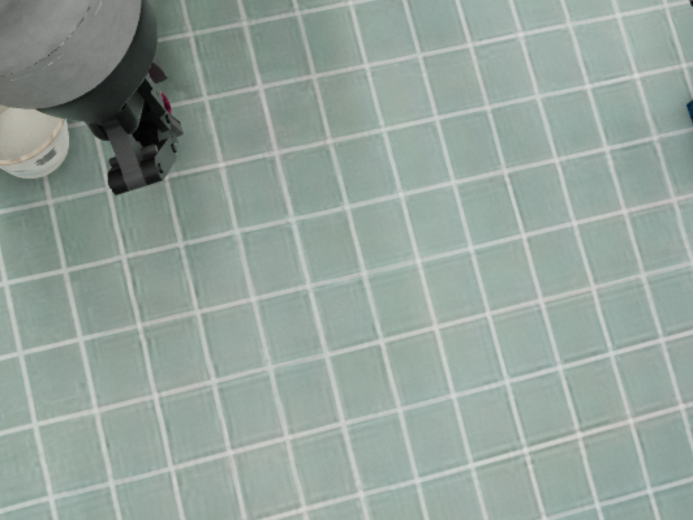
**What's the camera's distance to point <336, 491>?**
Approx. 63.3 centimetres.

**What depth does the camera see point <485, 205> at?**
Approx. 67.8 centimetres.

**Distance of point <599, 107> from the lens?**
Approx. 70.1 centimetres.

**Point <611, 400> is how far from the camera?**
Approx. 66.8 centimetres.

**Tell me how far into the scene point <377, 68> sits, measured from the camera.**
Approx. 68.3 centimetres.

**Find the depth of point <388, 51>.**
Approx. 68.6 centimetres.

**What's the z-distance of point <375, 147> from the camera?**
Approx. 67.4 centimetres.

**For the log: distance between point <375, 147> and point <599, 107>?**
Approx. 17.0 centimetres.

